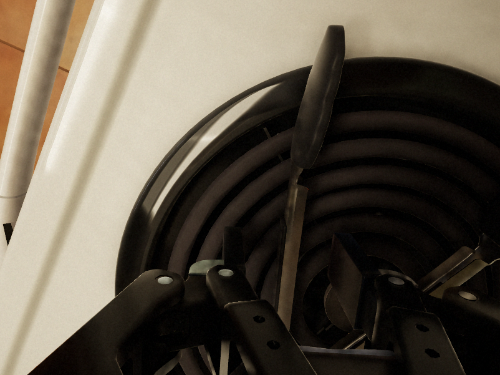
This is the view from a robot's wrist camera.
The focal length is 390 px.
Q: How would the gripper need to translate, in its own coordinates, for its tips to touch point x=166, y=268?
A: To bring the fingertips to point x=166, y=268, the gripper must move 5.6 cm to the left, 2.8 cm down and 3.3 cm forward.
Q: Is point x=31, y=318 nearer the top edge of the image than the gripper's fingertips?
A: No.
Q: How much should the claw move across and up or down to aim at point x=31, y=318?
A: The end effector points straight at point x=31, y=318 after shifting 12.7 cm to the left and 5.3 cm down.
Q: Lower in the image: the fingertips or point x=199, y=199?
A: In the image, the fingertips appear lower than point x=199, y=199.
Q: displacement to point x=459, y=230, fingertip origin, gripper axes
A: I can touch point x=459, y=230 with my fingertips by moving 8.3 cm to the right, 0.2 cm up and 1.5 cm forward.
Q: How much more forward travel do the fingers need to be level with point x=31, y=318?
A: In the pointing direction, the distance still to close between the jaws and point x=31, y=318 is 2.5 cm.
